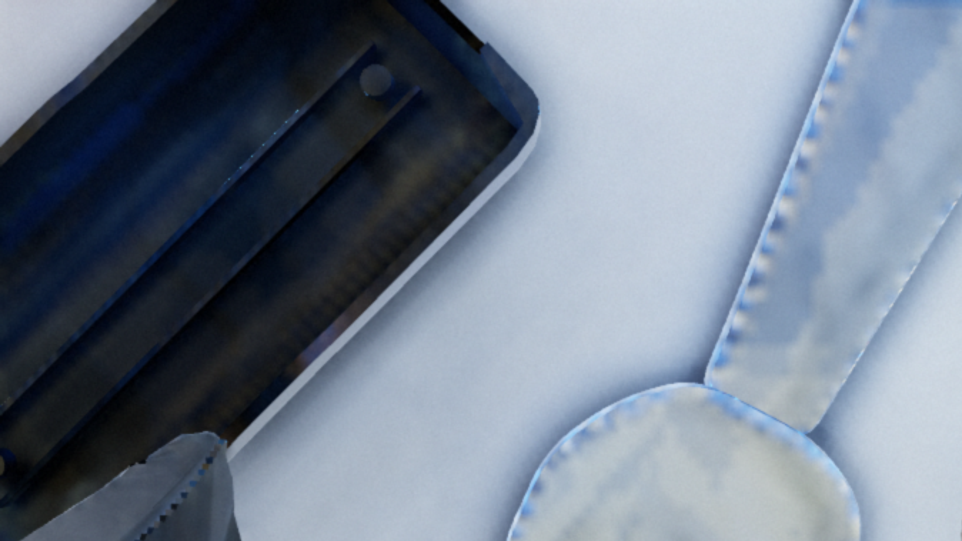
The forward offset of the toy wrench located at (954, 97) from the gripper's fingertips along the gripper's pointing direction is 4in.
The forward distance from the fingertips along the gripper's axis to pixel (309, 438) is 3in.
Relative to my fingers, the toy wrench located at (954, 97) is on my right.
